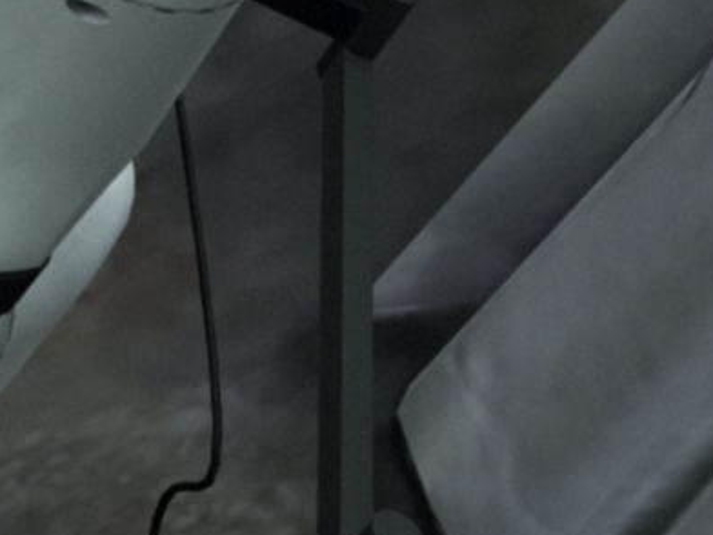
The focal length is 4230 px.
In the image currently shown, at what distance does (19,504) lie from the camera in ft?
10.619

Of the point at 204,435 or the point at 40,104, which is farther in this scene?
the point at 204,435

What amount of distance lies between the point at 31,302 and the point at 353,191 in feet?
1.868

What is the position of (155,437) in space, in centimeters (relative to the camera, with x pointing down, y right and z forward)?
(13.6, -16.0, 337.3)

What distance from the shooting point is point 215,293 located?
11.596 ft

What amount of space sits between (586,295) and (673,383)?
11.3 cm

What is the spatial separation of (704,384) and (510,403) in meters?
0.200

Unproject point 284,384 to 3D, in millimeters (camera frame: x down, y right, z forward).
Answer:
(97, -59, 3503)

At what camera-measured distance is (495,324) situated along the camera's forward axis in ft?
11.193

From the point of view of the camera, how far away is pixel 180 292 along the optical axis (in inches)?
138.26

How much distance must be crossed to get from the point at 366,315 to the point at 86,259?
47.2 cm

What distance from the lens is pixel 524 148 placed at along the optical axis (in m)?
3.460

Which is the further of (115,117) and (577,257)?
(577,257)

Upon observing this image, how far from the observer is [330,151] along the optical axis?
7.050ft

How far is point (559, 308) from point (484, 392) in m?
0.109

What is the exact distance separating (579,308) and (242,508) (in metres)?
0.313

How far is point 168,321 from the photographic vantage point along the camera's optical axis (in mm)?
3478

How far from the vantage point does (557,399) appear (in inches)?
131.27

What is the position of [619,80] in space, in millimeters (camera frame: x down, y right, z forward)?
(-151, 213, 3438)

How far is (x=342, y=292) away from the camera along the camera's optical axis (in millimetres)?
2055
